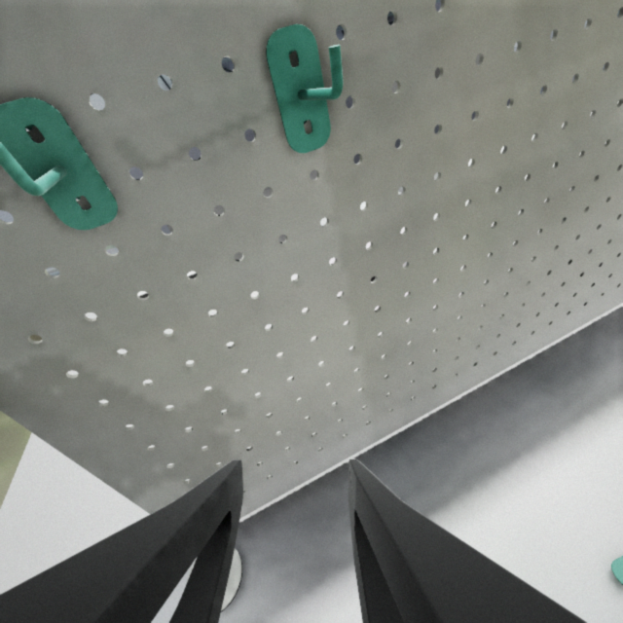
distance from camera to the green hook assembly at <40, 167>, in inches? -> 4.7 inches
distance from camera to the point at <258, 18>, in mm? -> 123 millimeters
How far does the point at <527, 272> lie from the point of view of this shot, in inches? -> 11.0 inches
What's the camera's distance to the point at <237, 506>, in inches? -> 3.7 inches
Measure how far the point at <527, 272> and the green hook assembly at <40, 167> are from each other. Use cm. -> 33.6 centimeters
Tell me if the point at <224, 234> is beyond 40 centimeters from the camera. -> No
